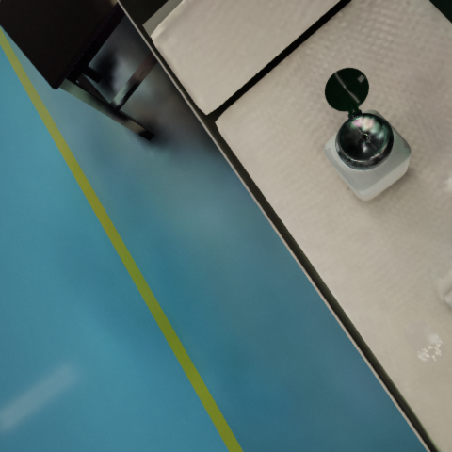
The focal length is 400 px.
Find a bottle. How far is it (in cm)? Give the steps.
Location: (356, 157)
Edge pixels: (324, 153), (383, 116)
Size in the image = √((383 - 324)² + (153 - 116)²) = 70 px
True size ≈ 6.1 cm
Depth = focal length · true size / size in the image = 400 · 6.1 / 70 = 34.9 cm
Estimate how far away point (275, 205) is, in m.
0.471
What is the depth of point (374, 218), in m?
0.428
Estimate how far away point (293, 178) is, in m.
0.465
